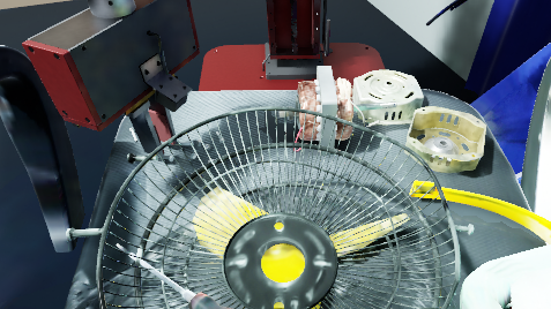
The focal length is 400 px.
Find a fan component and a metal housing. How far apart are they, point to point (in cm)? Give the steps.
Fan component: at (322, 248), depth: about 37.4 cm
Metal housing: at (467, 134), depth: about 52.3 cm
Gap across the image: about 23.1 cm
Depth gap = 52.3 - 37.4 = 14.9 cm
Straight-line distance = sqrt(gap across the image^2 + depth gap^2) = sqrt(23.1^2 + 14.9^2) = 27.5 cm
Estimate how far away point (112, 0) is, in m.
0.34
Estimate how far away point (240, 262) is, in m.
0.36
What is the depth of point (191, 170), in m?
0.47
